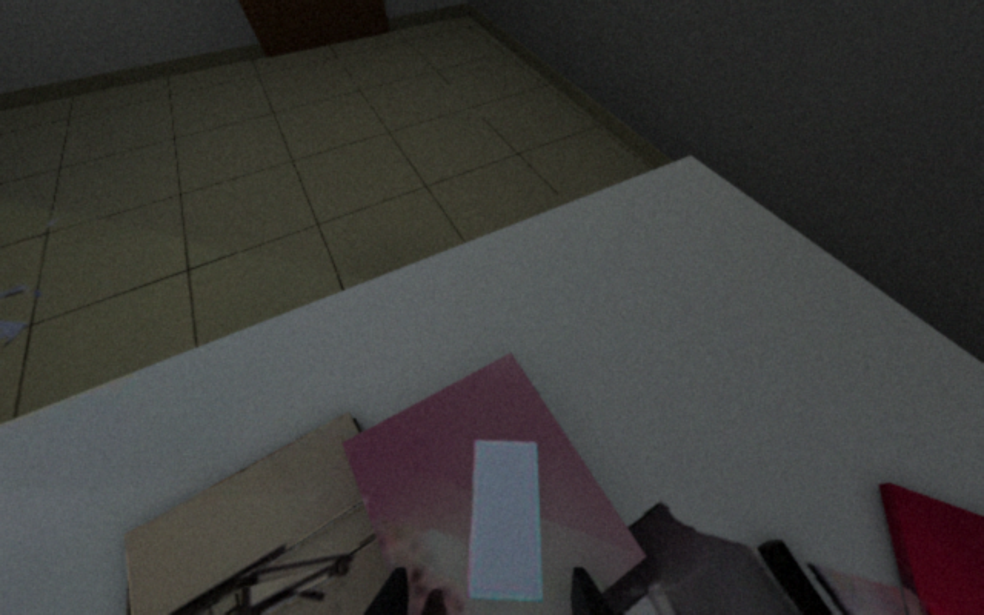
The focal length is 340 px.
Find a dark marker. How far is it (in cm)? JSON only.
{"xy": [798, 591], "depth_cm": 14.4}
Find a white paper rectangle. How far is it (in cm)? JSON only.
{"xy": [517, 571], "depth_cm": 11.7}
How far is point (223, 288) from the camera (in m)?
1.177
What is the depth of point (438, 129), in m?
1.681
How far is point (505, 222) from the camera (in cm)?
134.2
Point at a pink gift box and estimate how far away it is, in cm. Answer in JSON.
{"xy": [428, 531], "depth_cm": 12.3}
